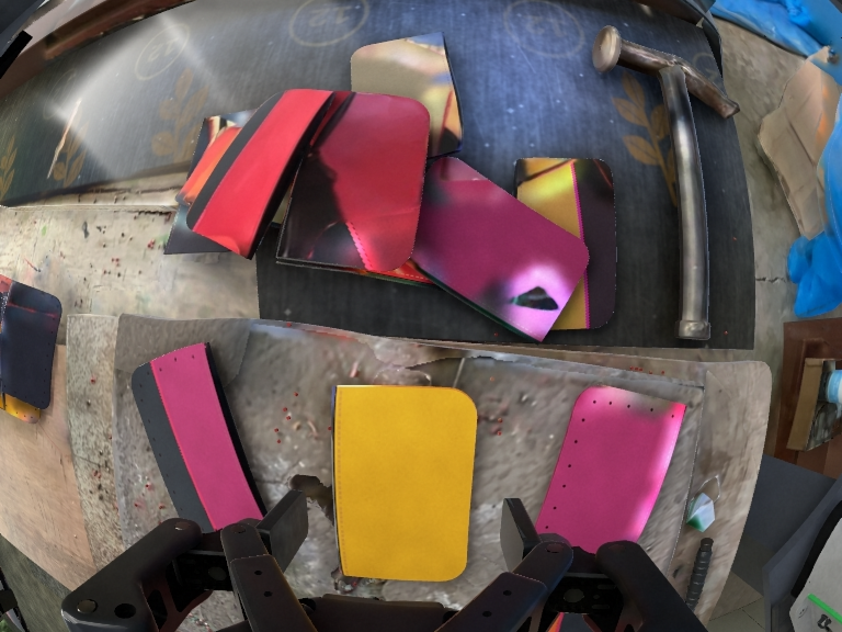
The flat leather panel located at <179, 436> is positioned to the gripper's left.
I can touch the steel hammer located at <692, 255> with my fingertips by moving 19 cm right, 12 cm up and 6 cm forward.
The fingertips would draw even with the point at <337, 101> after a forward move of 5 cm.
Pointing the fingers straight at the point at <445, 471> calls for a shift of 2 cm right and 1 cm up.
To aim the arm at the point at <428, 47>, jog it 1 cm right and 28 cm up.
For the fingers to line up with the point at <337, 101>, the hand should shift 5 cm left.
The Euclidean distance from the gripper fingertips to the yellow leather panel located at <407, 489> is 3 cm.
